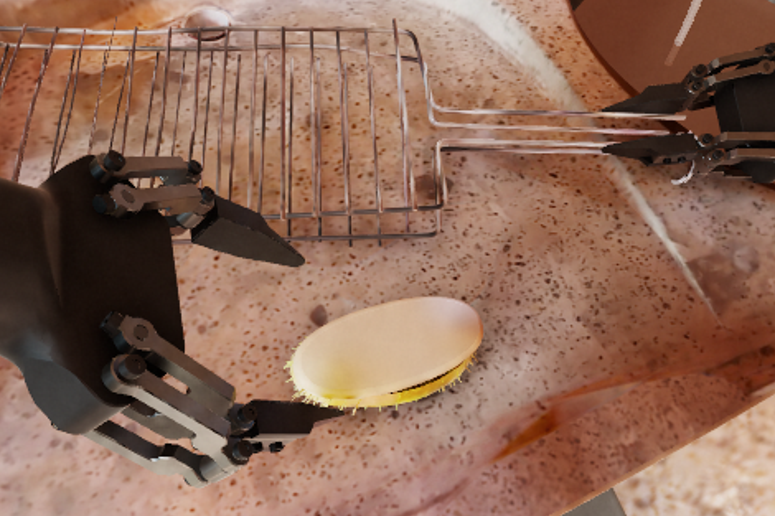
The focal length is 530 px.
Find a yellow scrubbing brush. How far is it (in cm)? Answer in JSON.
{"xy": [389, 338], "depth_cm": 30.3}
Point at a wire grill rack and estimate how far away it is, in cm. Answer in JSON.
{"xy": [376, 210], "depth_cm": 32.6}
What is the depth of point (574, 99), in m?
0.42
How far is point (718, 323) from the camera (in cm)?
35.4
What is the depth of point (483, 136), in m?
0.42
